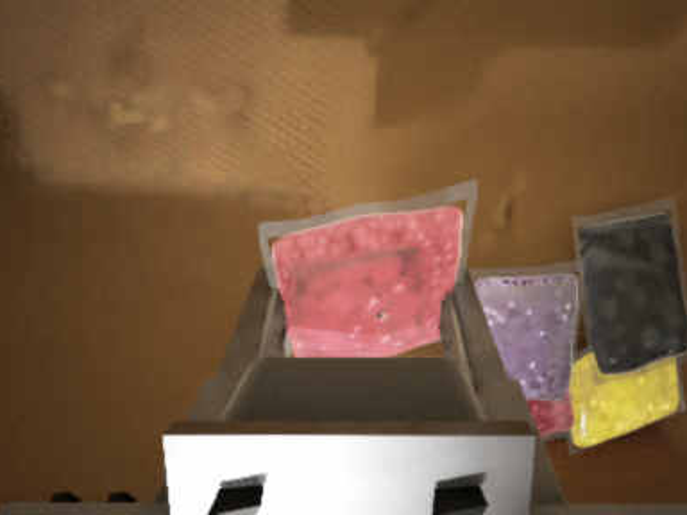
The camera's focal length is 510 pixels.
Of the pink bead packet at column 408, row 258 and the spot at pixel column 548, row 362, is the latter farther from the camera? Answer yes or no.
yes
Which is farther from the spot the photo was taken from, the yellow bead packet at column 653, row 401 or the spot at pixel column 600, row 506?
yellow bead packet at column 653, row 401
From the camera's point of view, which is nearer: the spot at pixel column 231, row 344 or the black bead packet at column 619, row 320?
spot at pixel column 231, row 344
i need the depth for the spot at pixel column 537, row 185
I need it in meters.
0.222
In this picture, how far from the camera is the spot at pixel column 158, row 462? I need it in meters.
0.237
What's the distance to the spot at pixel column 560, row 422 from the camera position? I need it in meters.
0.208
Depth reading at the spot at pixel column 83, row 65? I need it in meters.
0.237
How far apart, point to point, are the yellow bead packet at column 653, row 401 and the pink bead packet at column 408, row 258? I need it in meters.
0.159
